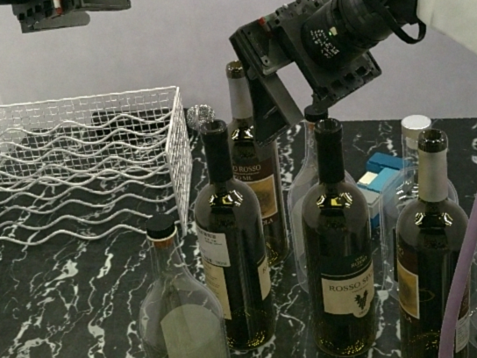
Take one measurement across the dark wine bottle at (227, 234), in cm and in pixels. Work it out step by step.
Physical size: about 7.3 cm
Opposite edges: (198, 239), (262, 230)
Size in pixels = sqrt((262 - 198)^2 + (239 - 230)^2) = 65 px
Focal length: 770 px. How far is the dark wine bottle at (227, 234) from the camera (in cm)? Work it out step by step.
Distance from the camera = focal length * physical size / size in pixels = 770 * 7.3 / 65 = 86.5 cm
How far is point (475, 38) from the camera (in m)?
0.530
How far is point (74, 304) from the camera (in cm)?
103.7
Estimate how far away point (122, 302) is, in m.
1.029
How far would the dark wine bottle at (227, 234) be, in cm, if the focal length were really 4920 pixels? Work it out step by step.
Distance from the camera = focal length * physical size / size in pixels = 4920 * 7.3 / 65 = 552.6 cm
